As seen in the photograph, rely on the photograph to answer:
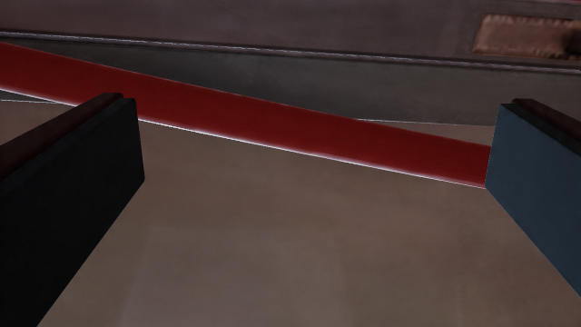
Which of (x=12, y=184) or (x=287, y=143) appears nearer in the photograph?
(x=12, y=184)

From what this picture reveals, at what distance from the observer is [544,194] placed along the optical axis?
0.079 meters

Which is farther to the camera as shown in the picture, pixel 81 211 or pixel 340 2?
pixel 340 2

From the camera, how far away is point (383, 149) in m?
0.206

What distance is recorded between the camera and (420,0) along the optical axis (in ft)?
0.718

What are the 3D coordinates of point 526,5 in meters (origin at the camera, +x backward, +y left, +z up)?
(-0.222, -0.113, 0.075)

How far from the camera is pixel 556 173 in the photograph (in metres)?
0.075

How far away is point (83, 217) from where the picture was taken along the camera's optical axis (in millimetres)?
75

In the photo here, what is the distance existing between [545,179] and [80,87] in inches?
7.02

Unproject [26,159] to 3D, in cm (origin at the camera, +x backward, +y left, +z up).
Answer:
(-6.4, 3.6, 0.1)

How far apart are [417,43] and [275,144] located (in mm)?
89

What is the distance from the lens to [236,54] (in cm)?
22.8

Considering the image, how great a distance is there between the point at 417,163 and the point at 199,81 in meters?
0.114

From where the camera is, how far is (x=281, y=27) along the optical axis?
0.222 meters

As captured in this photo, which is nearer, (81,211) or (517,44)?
(81,211)

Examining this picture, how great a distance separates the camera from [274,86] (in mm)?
237

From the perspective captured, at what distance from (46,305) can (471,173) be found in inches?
7.36
